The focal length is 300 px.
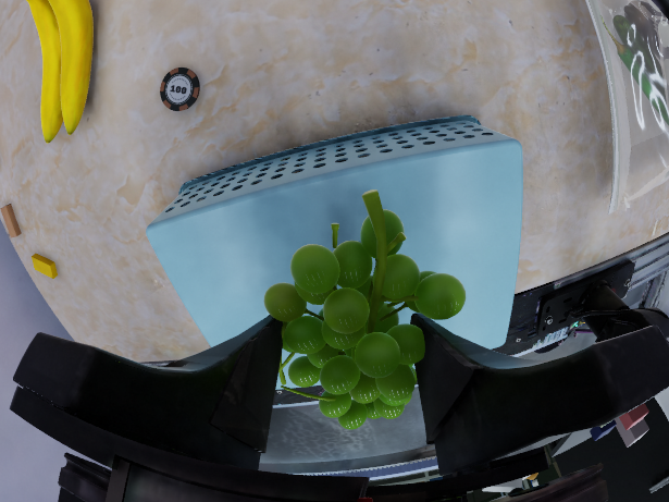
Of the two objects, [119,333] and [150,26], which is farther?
[119,333]

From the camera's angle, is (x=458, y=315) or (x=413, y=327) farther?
(x=458, y=315)

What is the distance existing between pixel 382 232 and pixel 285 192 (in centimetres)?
9.3

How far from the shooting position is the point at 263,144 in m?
0.241

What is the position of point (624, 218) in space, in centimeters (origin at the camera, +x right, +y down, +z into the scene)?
(40.4, -4.3, 27.1)

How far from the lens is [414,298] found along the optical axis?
0.108m

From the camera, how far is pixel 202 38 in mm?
191

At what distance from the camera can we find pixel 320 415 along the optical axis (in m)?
0.501

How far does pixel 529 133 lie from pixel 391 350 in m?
0.259

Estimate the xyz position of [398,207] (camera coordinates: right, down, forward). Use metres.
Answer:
(0.040, -0.027, 0.180)

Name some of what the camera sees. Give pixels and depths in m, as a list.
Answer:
- yellow block (42, 264): 0.288 m
- brown wooden block (13, 229): 0.259 m
- poker chip (187, 90): 0.210 m
- yellow bananas (67, 78): 0.163 m

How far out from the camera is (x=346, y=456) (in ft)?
2.009

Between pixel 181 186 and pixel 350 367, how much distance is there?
22.7cm

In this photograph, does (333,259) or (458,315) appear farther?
(458,315)

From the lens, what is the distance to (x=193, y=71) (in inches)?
8.02

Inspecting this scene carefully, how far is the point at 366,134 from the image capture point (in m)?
0.236

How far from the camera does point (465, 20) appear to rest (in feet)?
0.602

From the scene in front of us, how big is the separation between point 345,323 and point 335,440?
0.597 meters
